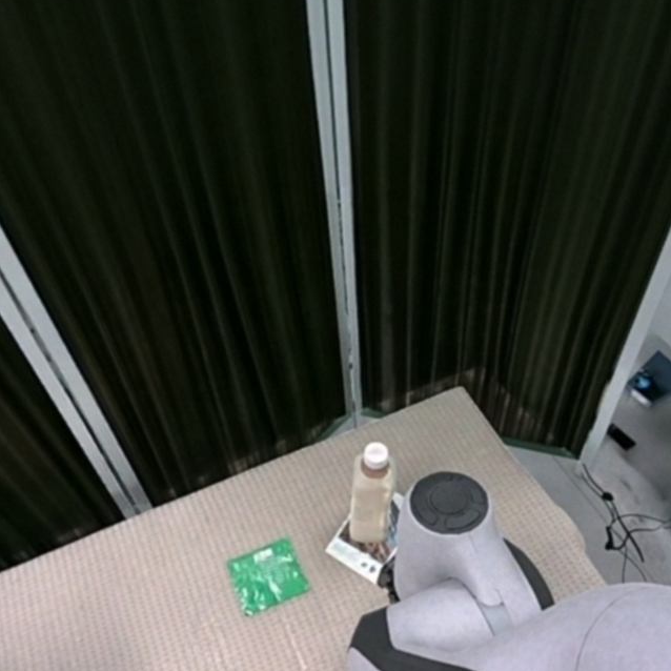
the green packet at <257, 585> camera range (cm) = 102
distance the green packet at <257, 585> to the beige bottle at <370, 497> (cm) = 23
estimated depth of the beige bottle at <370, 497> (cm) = 94
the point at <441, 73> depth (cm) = 117
